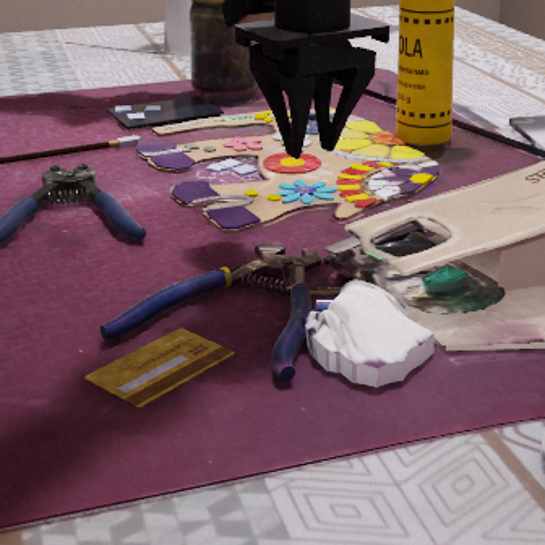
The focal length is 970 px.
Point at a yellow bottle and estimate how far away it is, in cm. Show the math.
Location: (417, 64)
Endpoints: (397, 64), (454, 65)
Size in the image = sqrt((454 - 397)^2 + (65 - 64)^2) = 57 px
True size ≈ 5.9 cm
Distance = focal length * true size / size in the image = 970 * 5.9 / 57 = 100.4 cm
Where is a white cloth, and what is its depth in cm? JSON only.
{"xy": [346, 333], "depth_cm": 64.1}
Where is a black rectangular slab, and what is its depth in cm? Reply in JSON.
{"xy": [198, 107], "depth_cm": 117.4}
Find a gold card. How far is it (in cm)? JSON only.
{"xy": [182, 364], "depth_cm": 64.5}
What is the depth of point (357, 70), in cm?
72.0
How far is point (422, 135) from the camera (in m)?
1.05
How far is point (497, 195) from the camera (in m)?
0.78
